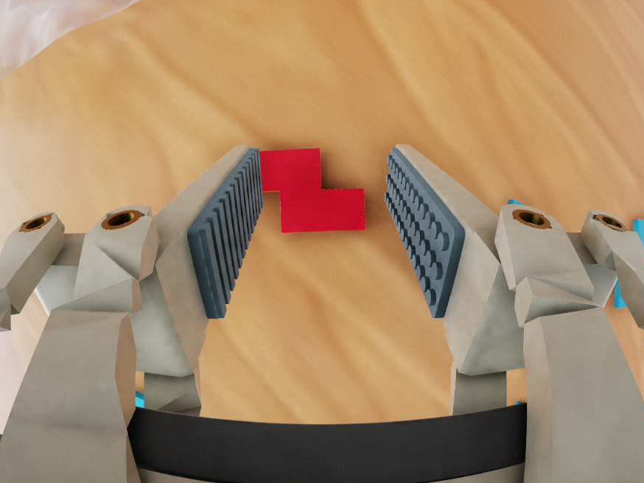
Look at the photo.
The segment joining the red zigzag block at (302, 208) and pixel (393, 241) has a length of four centimetres.
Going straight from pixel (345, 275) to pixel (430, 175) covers six centimetres.
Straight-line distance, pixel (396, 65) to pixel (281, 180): seven centimetres.
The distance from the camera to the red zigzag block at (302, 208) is twelve centimetres.
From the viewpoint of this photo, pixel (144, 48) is twelve centimetres away.
